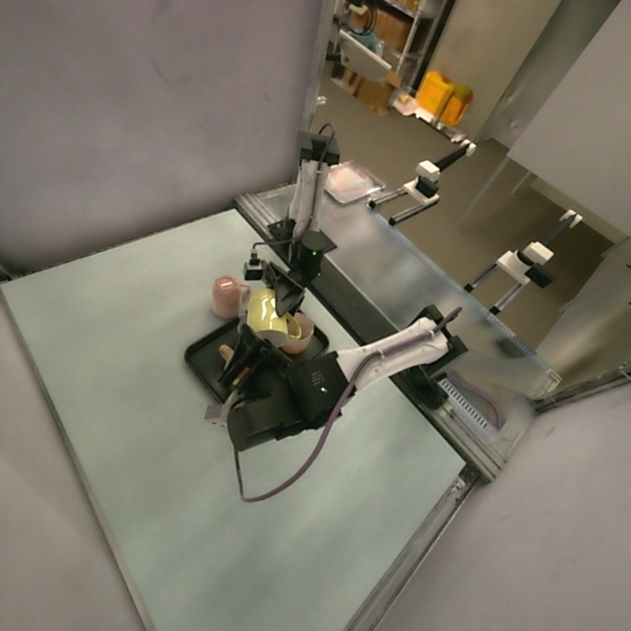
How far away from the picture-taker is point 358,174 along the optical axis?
4.690 feet

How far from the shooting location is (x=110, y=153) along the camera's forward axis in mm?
782

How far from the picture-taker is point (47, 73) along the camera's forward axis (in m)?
0.608

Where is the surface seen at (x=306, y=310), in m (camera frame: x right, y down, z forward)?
(-0.028, -0.016, 0.947)

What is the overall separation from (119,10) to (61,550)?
0.970 metres

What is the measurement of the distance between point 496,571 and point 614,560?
0.192 meters

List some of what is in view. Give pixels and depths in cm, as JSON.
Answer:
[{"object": "pink mug", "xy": [225, 292], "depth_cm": 78.9}]

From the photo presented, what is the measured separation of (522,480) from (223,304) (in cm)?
83.5

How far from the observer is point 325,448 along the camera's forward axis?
2.417ft

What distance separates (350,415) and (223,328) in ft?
1.364

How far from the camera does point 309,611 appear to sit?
572 mm

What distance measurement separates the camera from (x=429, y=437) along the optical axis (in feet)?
2.648

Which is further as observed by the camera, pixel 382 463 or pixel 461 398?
pixel 461 398

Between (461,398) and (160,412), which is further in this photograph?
(461,398)

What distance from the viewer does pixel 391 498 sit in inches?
27.83

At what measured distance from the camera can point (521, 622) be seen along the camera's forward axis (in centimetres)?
41.3

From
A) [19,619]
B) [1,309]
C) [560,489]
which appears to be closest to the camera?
[19,619]

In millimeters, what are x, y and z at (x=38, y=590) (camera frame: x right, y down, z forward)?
(-321, 319, 350)
